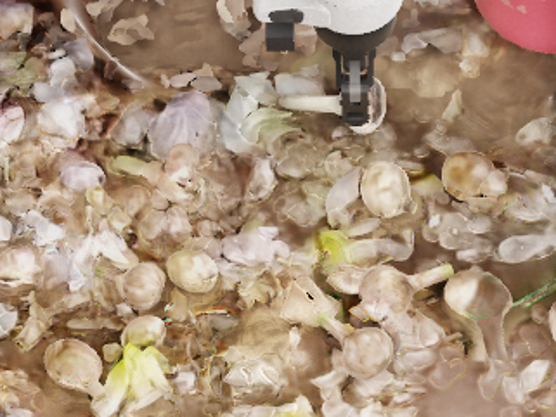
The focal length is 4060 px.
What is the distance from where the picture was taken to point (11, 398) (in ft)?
11.74

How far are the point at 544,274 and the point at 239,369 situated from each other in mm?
298

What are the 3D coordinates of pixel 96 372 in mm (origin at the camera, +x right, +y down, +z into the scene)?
(-160, 144, 3569)

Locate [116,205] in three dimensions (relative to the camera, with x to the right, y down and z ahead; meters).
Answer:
(-0.145, -0.003, 3.649)

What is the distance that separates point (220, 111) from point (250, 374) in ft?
0.93

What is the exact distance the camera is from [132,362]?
357.3 centimetres

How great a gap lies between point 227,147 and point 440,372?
30.0 cm

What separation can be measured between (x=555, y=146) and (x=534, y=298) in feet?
0.55

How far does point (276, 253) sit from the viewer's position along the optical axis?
3666mm

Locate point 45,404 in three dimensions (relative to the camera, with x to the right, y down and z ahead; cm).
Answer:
(-20.5, 17.3, 358.5)

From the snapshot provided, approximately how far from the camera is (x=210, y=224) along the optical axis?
368.0 centimetres

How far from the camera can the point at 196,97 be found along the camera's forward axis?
375.0 centimetres

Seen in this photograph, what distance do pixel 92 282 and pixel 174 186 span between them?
0.11m

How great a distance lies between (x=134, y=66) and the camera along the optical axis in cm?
379.3

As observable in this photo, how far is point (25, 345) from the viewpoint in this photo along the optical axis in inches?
141.73

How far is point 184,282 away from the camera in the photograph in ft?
11.90

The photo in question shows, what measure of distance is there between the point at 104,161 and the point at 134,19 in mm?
190

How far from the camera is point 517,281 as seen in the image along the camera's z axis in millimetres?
3677
